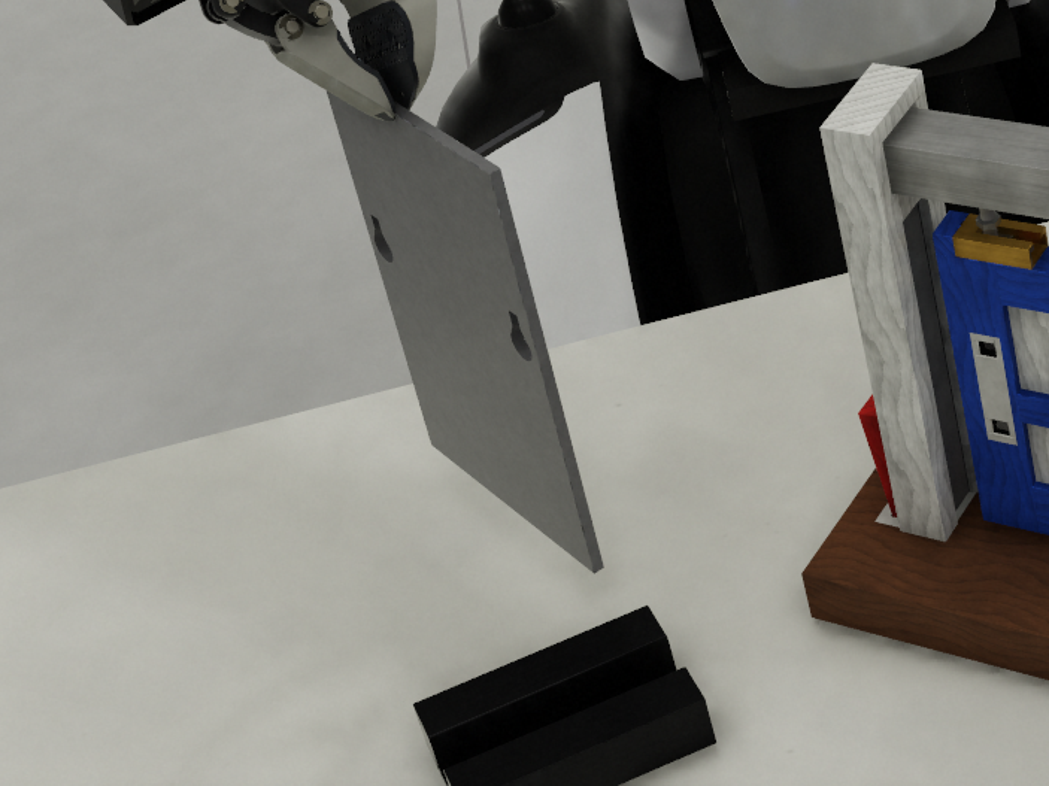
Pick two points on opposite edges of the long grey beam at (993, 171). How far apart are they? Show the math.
Real span ≈ 3.1 cm
Opposite edges: (987, 208), (1002, 121)
Span in the image = √((1002 - 987)² + (208 - 121)²) = 88 px
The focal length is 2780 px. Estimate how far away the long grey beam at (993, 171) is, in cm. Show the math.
Depth = focal length · real span / span in the image = 2780 · 3.1 / 88 = 97.9 cm
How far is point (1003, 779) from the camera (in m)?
1.012
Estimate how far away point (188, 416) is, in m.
2.343
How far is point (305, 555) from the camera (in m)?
1.203
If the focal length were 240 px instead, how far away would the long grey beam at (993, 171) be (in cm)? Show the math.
Depth = focal length · real span / span in the image = 240 · 3.1 / 88 = 8.5 cm
